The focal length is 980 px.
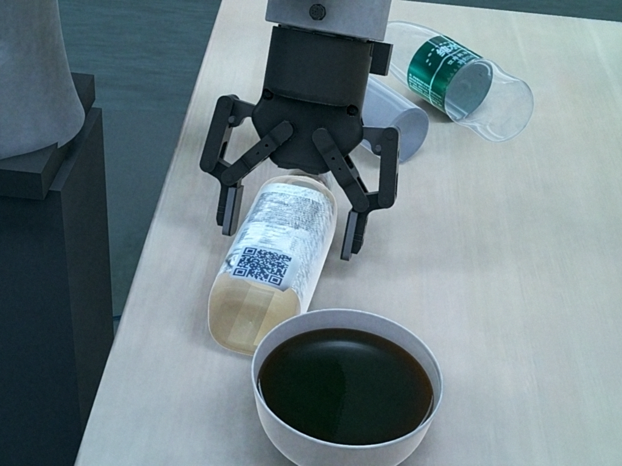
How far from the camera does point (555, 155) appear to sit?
924mm

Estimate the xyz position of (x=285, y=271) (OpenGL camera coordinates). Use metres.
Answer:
(-0.017, -0.026, -0.656)

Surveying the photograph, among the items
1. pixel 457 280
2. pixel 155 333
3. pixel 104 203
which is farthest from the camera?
pixel 104 203

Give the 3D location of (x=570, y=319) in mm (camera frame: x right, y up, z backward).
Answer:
(194, -65, -736)

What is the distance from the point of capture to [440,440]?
24.84 inches

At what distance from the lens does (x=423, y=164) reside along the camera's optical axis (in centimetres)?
89.3

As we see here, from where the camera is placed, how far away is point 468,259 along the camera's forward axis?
0.785 meters

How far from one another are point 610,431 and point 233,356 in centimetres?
25.6

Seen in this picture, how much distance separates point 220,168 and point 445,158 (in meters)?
0.254

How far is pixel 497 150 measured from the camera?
923 millimetres

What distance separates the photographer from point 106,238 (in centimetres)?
101.3

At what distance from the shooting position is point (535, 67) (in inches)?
42.04

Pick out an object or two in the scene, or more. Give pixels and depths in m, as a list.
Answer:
- clear bottle (503, 95): 0.887 m

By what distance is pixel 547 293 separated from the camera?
759 millimetres

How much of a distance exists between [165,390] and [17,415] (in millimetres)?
405

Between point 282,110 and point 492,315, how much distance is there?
218mm

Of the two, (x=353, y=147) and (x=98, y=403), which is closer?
(x=98, y=403)

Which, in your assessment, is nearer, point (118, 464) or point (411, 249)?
point (118, 464)
